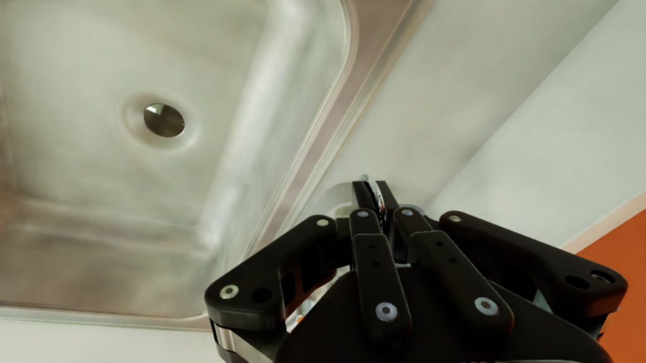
Pick the farther one: the point at (136, 73) or the point at (153, 187).
=> the point at (153, 187)
Please tell me whether the point at (317, 234) or the point at (405, 118) is farther from the camera.
=> the point at (405, 118)
Work out how far the point at (184, 230) is from the camera's viewpoint.
=> ~436 mm
The point at (568, 135) is it farther from camera than the point at (0, 146)?
=> nope
How far is the point at (136, 73) to the point at (405, 118)?
=> ~262 mm
Taking depth into account, what's the distance between the point at (568, 135) and the point at (0, 146)?
=> ~526 mm
